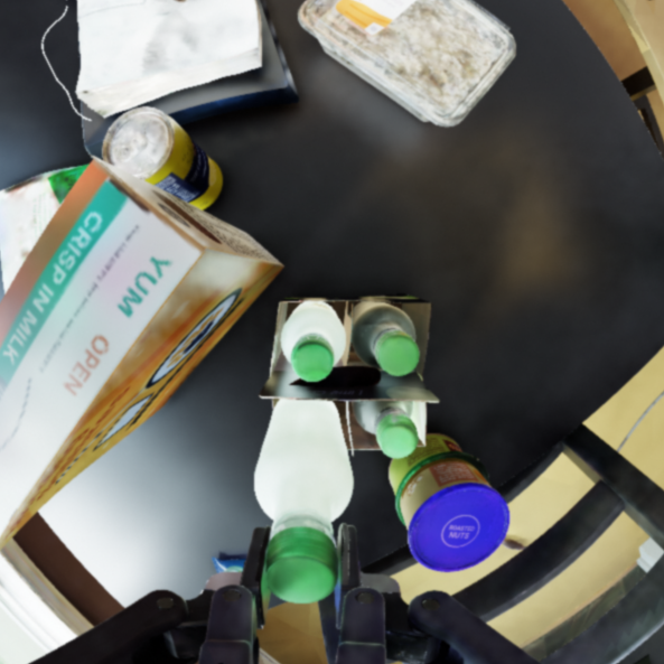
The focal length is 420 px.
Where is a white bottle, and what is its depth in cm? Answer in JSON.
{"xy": [293, 467], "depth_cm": 17.4}
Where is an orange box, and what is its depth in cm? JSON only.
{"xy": [152, 305], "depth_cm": 11.1}
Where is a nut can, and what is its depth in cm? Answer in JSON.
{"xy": [436, 494], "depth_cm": 29.6}
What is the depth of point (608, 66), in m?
0.373
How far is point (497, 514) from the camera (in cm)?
29.1
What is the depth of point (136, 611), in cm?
8.6
